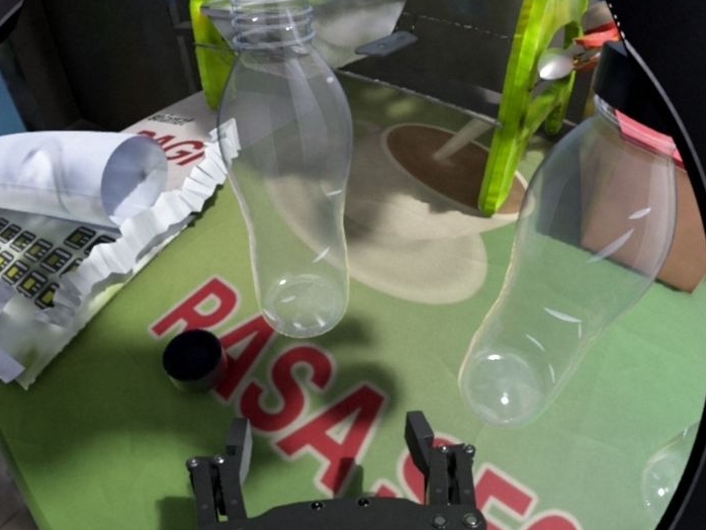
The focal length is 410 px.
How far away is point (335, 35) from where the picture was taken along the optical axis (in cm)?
42.3

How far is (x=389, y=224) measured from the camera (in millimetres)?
360

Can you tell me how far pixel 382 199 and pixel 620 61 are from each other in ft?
0.956

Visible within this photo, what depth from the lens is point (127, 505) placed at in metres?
0.185

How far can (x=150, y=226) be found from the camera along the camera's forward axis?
30.8 centimetres

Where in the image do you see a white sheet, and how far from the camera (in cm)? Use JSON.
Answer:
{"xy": [59, 267], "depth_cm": 31.3}

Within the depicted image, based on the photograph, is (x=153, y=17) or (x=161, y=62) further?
(x=161, y=62)

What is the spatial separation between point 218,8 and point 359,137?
222mm

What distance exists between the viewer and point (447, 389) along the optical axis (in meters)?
0.250

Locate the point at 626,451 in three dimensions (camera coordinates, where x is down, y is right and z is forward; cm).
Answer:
(11.7, 18.9, 21.6)

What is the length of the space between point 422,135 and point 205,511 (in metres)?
0.457

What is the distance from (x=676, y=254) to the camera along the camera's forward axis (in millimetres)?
301

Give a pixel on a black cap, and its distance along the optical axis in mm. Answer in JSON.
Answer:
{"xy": [181, 360], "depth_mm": 255}

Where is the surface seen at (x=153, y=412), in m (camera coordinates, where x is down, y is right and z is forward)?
(0.094, -0.127, 0.230)

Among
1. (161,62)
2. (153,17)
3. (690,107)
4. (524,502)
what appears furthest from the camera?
(161,62)

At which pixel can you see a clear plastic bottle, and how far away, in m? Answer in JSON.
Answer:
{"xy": [287, 94], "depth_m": 0.158}

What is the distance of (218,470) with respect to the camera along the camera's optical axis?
0.137 m

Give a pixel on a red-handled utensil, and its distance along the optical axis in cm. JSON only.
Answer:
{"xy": [546, 68], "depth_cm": 25.5}

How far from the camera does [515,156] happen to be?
0.359 meters

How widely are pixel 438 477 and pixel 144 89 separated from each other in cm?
195.2

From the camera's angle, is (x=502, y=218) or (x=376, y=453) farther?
(x=502, y=218)
